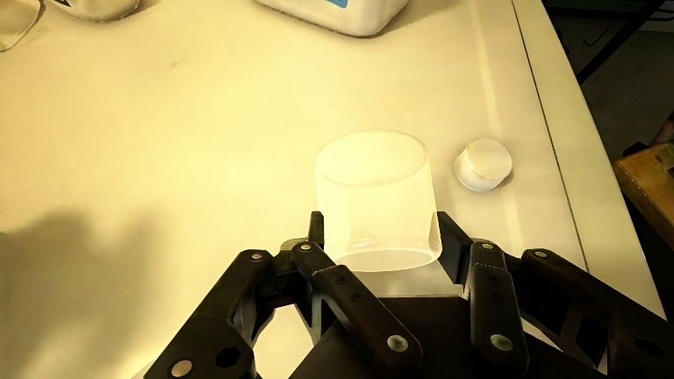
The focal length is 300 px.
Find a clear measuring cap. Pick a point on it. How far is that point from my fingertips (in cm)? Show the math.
Where the fingertips would meet: pixel (376, 223), depth ≈ 17.3 cm
Clear measuring cap: pixel (392, 181), depth ≈ 14.2 cm
Forward = object depth - fingertip depth = 14.2 - 17.3 = -3.1 cm
Right of the fingertips ≈ 0.4 cm
Down from the fingertips ≈ -2.3 cm
Total distance = √(forward² + right² + down²) = √((-3.1)² + 0.4² + (-2.3)²) = 3.9 cm
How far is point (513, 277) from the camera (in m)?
0.12
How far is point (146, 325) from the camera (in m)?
0.18
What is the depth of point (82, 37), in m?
0.28
